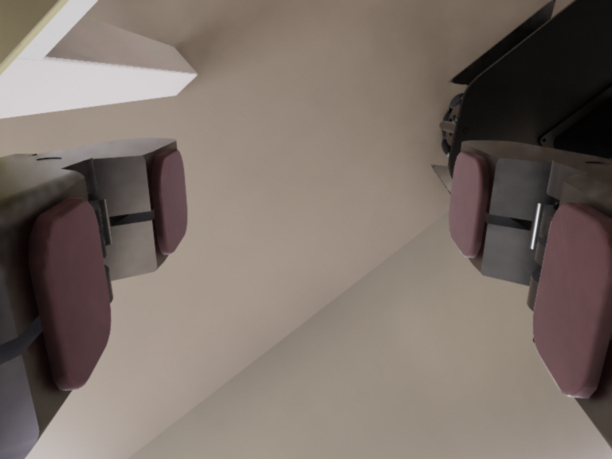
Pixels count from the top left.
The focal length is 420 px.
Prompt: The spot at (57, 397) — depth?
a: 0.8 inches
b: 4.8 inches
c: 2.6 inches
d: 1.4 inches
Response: c: 2.6 inches

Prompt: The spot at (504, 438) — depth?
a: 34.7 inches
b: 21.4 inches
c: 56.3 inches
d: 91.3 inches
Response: c: 56.3 inches

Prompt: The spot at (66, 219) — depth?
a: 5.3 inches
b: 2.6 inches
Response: b: 2.6 inches

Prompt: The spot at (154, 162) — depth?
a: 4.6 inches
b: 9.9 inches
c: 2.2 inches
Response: a: 4.6 inches

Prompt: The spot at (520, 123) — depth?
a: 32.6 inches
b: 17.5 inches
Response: a: 32.6 inches

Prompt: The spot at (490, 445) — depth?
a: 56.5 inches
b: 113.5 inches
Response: a: 56.5 inches

